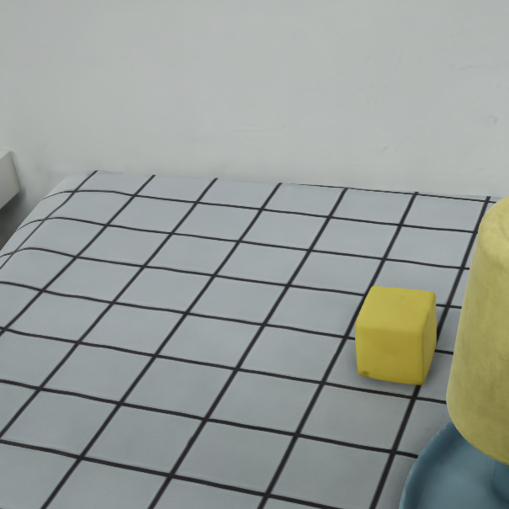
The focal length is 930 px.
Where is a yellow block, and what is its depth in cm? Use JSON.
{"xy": [396, 335], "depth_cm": 44.7}
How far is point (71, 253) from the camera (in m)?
0.586
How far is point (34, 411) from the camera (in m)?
0.467
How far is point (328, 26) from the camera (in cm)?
57.0
